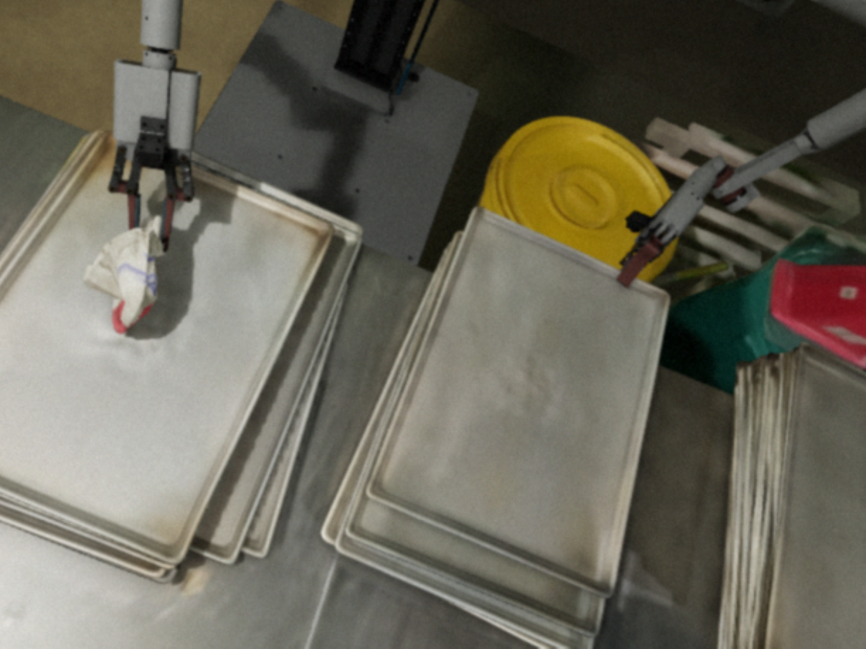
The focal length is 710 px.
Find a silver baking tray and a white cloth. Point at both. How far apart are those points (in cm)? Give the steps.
Silver baking tray: pixel (503, 571), depth ≈ 86.2 cm
White cloth: pixel (132, 281), depth ≈ 74.8 cm
Gap in the image plane ≈ 53.7 cm
Depth gap = 86.2 - 74.8 = 11.4 cm
Total distance = √(gap in the image plane² + depth gap²) = √(53.7² + 11.4²) = 54.9 cm
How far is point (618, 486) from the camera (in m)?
0.94
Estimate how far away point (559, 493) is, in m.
0.91
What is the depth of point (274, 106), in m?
1.64
